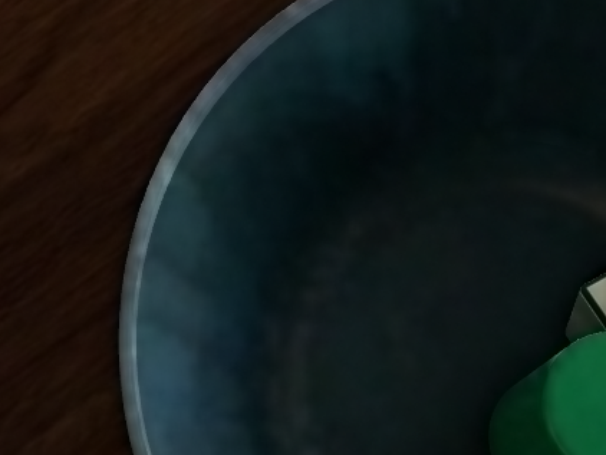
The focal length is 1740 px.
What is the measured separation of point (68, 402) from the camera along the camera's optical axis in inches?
15.79

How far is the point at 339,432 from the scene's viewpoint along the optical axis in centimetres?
40.2

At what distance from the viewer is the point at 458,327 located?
1.346 feet

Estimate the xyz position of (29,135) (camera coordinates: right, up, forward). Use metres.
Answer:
(-0.066, 0.022, 0.415)

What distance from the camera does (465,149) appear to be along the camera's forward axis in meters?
0.41

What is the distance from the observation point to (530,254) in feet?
1.36

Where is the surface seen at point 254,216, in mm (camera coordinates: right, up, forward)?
(-11, 3, 386)

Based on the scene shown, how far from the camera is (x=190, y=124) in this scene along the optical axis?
347 mm

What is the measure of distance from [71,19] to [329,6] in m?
0.09

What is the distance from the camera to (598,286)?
1.256ft

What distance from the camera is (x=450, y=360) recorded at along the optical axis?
1.339 feet

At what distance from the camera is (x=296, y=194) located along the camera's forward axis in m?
0.40

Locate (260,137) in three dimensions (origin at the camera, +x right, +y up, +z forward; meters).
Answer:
(-0.009, 0.019, 0.373)

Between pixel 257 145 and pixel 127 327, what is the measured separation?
0.06 m
